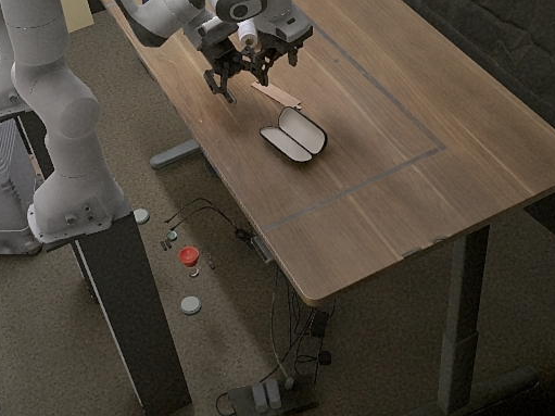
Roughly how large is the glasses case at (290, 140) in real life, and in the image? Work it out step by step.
Actual size ≈ 11.3 cm
Opposite edges: (279, 153), (310, 119)
Size in the image = √((310 - 279)² + (153 - 119)²) = 46 px
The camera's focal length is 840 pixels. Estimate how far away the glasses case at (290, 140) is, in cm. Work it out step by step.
Distance from the camera = focal length × actual size / size in the image = 840 × 11.3 / 46 = 206.3 cm
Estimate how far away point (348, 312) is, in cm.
271.6
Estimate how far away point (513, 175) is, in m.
1.889
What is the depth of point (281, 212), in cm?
188.5
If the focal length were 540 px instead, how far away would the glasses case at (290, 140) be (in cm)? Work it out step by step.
Distance from the camera = focal length × actual size / size in the image = 540 × 11.3 / 46 = 132.7 cm
